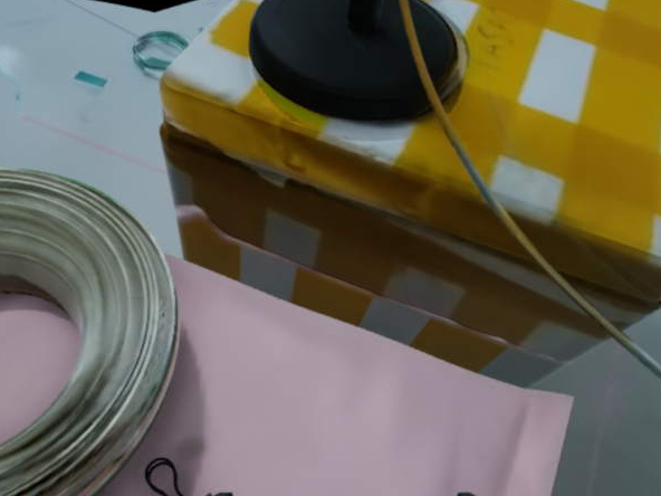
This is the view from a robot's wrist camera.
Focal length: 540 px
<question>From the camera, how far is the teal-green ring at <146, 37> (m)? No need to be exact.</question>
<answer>0.79 m, roughly.</answer>
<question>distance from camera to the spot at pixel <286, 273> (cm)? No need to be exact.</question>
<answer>Approximately 38 cm.</answer>
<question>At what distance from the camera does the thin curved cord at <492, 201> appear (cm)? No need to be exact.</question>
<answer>I'd say 18 cm.</answer>
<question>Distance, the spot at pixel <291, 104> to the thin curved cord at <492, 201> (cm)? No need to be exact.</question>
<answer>About 13 cm apart.</answer>
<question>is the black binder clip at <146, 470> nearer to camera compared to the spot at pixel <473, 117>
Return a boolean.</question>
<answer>True</answer>
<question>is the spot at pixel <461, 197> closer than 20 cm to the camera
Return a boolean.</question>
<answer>False</answer>
